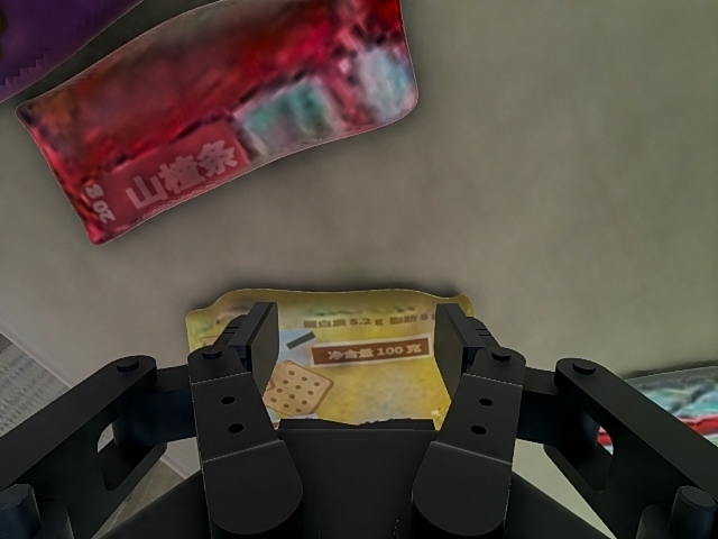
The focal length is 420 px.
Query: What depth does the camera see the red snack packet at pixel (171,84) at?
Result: Roughly 16.0 centimetres.
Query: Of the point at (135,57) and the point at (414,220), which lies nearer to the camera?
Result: The point at (135,57).
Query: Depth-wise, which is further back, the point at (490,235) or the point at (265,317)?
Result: The point at (490,235).
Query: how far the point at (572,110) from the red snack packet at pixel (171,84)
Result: Roughly 16.5 centimetres.
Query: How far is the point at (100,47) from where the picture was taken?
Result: Roughly 17.0 centimetres.
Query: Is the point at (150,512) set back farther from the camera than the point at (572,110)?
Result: No.
